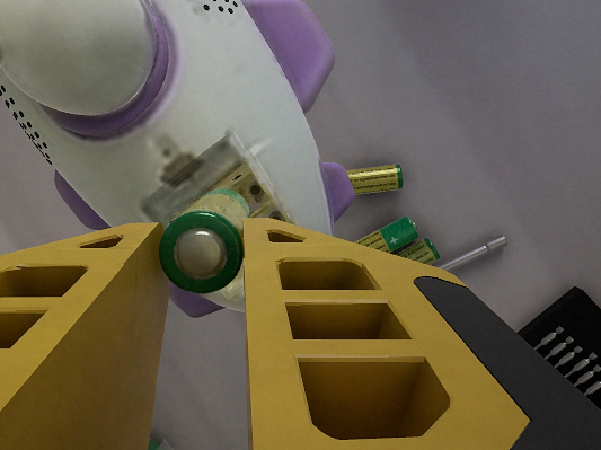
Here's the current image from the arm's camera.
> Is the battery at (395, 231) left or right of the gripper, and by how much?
8.0 centimeters to the right, roughly.
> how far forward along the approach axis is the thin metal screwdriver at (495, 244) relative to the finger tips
13.0 centimeters forward.
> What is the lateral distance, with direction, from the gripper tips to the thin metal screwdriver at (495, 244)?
Looks like 13.2 centimeters to the right.
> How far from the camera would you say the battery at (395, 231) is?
Its depth is about 25.9 centimeters.
